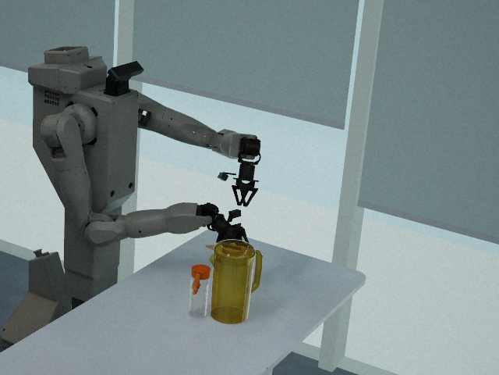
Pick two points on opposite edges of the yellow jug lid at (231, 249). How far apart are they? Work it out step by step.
Actual size ≈ 15.2 cm
Edges: (212, 249), (254, 249)
Size in the image = 254 - 212 = 42 px
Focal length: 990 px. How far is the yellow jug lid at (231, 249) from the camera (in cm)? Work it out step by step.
Depth = focal length * actual size / size in the image = 990 * 15.2 / 42 = 358.3 cm
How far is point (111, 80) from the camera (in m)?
3.744
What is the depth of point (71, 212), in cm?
378.6
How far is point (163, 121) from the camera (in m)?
4.029
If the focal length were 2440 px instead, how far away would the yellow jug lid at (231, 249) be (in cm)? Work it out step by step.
Depth = focal length * actual size / size in the image = 2440 * 15.2 / 42 = 883.0 cm
